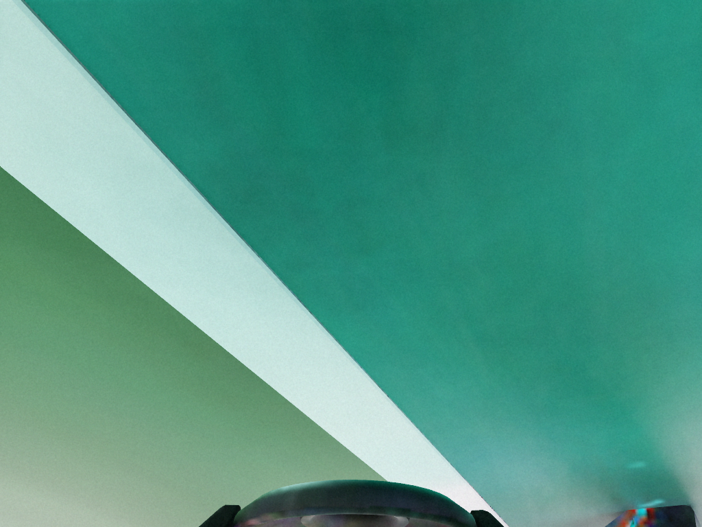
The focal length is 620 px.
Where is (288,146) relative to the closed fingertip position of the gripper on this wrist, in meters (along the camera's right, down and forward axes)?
(-0.012, -0.069, 0.007)

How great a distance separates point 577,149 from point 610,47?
0.021m

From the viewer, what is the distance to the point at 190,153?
116 mm

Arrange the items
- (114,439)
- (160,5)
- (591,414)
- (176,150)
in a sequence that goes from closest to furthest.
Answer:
1. (160,5)
2. (176,150)
3. (591,414)
4. (114,439)

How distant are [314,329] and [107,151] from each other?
71 millimetres

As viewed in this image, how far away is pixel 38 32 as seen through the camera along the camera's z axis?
9.5 centimetres

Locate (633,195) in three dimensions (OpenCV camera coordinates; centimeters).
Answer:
(5.6, -1.3, 12.3)

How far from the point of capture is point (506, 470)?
0.252 m

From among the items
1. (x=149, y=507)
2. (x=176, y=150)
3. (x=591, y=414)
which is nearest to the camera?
(x=176, y=150)

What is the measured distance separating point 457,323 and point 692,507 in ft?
0.675

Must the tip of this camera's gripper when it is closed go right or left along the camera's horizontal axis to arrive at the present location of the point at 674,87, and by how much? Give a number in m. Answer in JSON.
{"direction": "right", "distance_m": 0.053}

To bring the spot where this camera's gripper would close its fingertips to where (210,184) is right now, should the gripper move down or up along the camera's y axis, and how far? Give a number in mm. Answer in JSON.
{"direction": "up", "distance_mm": 63}

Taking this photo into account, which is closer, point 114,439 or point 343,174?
point 343,174

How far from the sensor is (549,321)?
161 mm

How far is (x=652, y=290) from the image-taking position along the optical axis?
149mm

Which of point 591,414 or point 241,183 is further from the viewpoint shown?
point 591,414

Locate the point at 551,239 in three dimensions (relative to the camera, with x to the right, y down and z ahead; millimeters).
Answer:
(43, -5, 135)

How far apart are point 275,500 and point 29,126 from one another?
0.252 feet

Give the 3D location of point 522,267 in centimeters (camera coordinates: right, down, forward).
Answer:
(3.9, 0.1, 14.3)

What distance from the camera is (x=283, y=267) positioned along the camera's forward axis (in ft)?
0.473

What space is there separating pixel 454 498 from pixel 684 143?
210 mm

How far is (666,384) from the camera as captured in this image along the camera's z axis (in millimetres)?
189

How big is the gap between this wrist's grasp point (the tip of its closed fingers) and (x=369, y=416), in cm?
10.1

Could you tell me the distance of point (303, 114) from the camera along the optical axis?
10.8 centimetres

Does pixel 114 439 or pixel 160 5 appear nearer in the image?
pixel 160 5

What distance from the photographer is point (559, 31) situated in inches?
3.74
